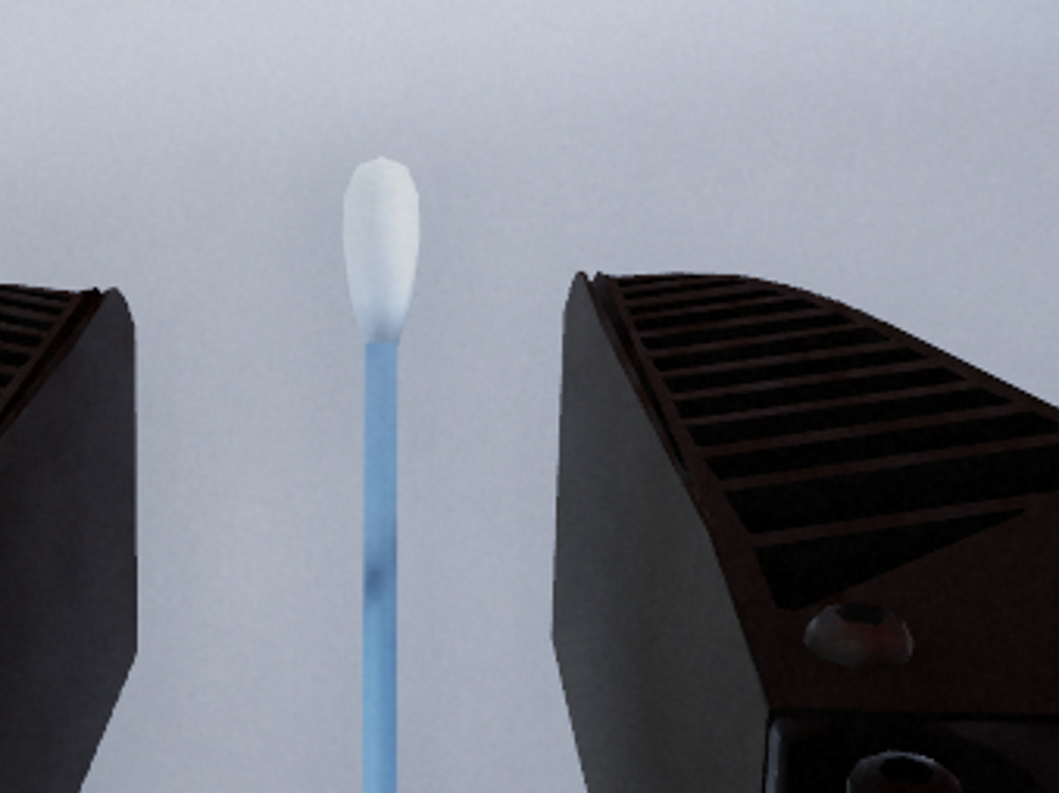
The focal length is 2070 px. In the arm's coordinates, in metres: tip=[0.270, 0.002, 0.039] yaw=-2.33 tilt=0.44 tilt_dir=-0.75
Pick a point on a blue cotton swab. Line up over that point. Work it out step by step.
Blue cotton swab: pixel (379, 241)
Going straight down, the gripper lands at: (359, 467)
Offset right in the image ≈ 0.001 m
Offset up in the image ≈ 0.016 m
Image right, in the arm's axes = (cos(yaw), sin(yaw)) = (cos(-2.33), sin(-2.33)) = (-0.688, -0.725)
Image up, in the arm's axes = (-sin(yaw), cos(yaw)) = (0.725, -0.688)
Move = offset right · image right + offset up · image up = 0.001 · (-0.688, -0.725) + 0.016 · (0.725, -0.688) = (0.011, -0.012) m
Goal = tip + move = (0.270, 0.002) + (0.011, -0.012) = (0.281, -0.010) m
Distance to move = √(0.011² + (-0.012)²) = 0.016 m
Lined up to begin with (within 0.02 m)? 0.016 < 0.02, so yes
